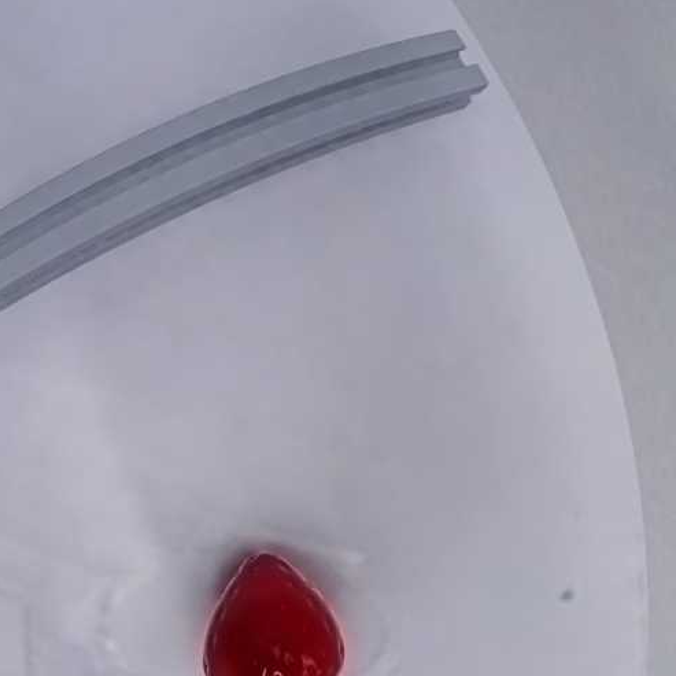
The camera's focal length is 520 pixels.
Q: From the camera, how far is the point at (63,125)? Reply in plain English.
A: I'd estimate 5 in.
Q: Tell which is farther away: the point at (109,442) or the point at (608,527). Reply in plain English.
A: The point at (608,527), I'd say.
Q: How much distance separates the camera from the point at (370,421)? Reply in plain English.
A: 6 in from the camera.
